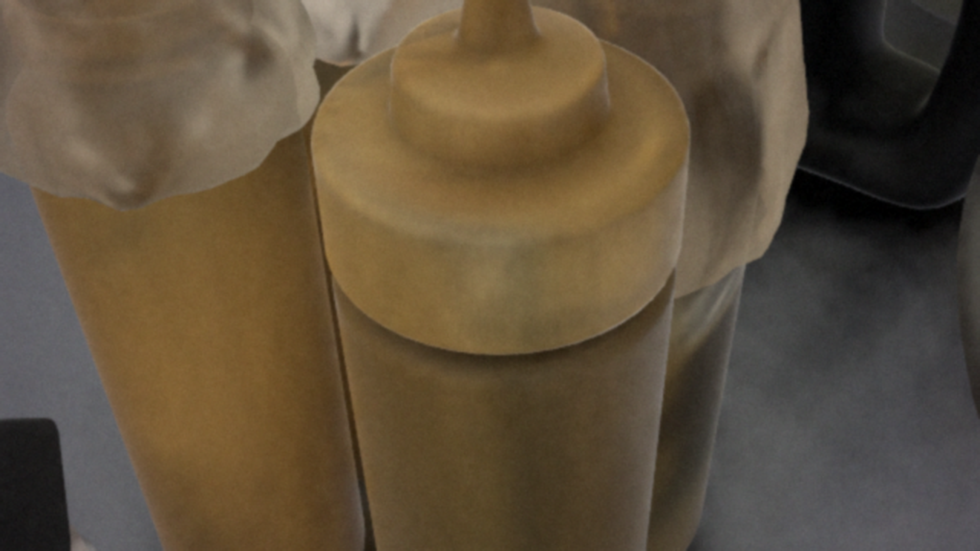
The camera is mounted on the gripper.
If I want the fingers aimed exactly at the spot at 421,120, how do I shift them without going forward in inches? Digits only. Count right and down as positive.
[-0.6, -1.0]
Current distance from fingertips to the spot at 870,446 in inches? Digits only.
10.7
Is the gripper going to be short of the spot at 827,403 even after moving 6 in in the direction it points?
Yes.
